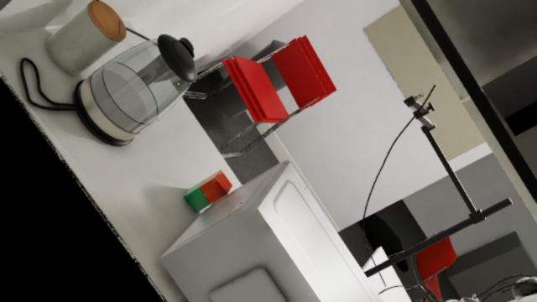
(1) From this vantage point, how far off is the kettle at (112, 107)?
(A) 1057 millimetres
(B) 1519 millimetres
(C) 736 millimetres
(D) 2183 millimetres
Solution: A
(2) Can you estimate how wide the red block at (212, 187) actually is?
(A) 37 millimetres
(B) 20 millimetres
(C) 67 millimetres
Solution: C
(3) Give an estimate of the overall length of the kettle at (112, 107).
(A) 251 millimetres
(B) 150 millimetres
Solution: A
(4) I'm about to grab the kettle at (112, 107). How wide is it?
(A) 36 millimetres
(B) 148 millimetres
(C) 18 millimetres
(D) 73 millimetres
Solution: B
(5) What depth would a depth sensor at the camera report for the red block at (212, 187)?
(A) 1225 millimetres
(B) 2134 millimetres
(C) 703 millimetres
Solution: A
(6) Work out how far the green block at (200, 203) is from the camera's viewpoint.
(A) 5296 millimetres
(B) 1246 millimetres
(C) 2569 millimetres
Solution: B
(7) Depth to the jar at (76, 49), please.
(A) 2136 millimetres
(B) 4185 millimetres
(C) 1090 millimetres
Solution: C
